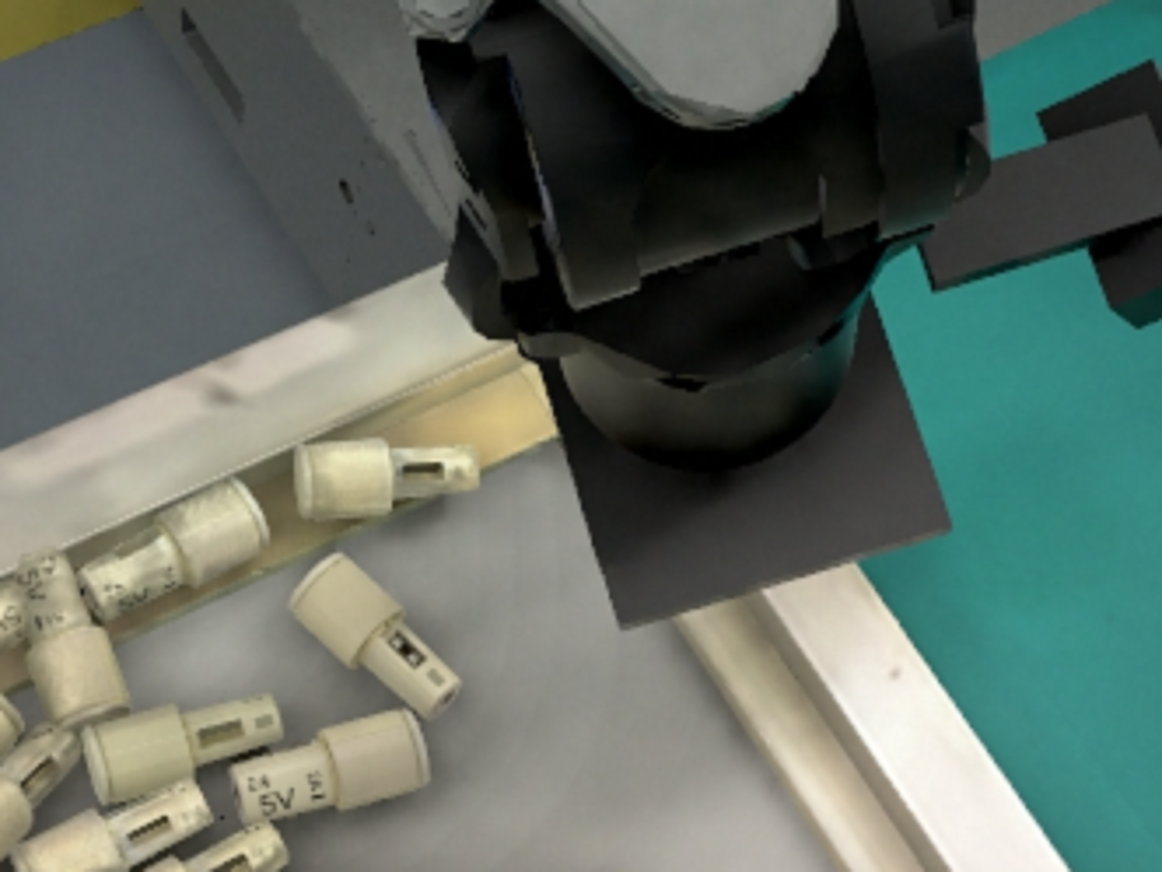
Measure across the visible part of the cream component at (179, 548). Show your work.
Physical size ≈ 4.7 cm
Opposite edges: (87, 599), (258, 506)
Size in the image = sqrt((258 - 87)^2 + (599 - 506)^2) = 195 px
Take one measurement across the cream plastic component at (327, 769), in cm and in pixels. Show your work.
Physical size ≈ 4.6 cm
Opposite edges: (234, 793), (424, 746)
Size in the image = sqrt((424 - 234)^2 + (793 - 746)^2) = 196 px
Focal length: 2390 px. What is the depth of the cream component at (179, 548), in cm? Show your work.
Distance = focal length * physical size / size in the image = 2390 * 4.7 / 195 = 57.6 cm
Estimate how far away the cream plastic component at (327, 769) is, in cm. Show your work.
Distance = focal length * physical size / size in the image = 2390 * 4.6 / 196 = 56.1 cm
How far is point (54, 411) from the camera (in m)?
1.426
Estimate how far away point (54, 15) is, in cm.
155.8
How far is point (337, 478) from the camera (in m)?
0.587
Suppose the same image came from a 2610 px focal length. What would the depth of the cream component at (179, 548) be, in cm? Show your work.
Distance = focal length * physical size / size in the image = 2610 * 4.7 / 195 = 62.9 cm
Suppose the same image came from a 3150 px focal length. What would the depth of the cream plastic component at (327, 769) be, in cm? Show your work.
Distance = focal length * physical size / size in the image = 3150 * 4.6 / 196 = 73.9 cm
